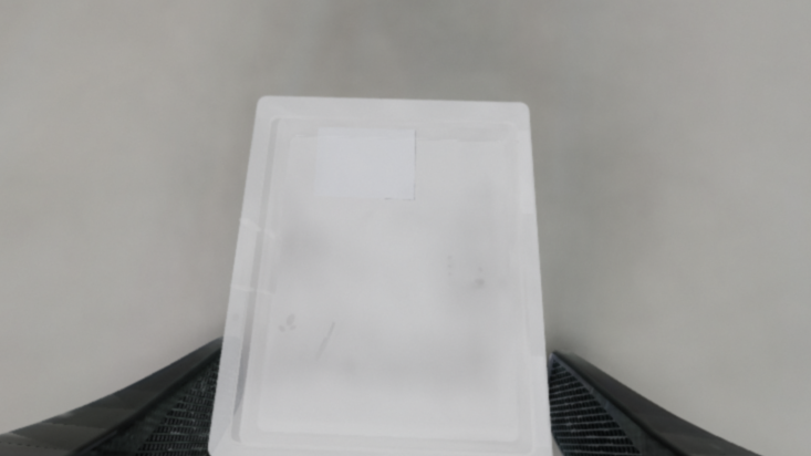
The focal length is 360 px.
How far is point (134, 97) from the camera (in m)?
0.151
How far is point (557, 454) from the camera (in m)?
0.117
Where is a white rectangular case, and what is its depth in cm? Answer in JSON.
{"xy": [412, 220], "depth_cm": 10.8}
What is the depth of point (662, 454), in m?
0.069
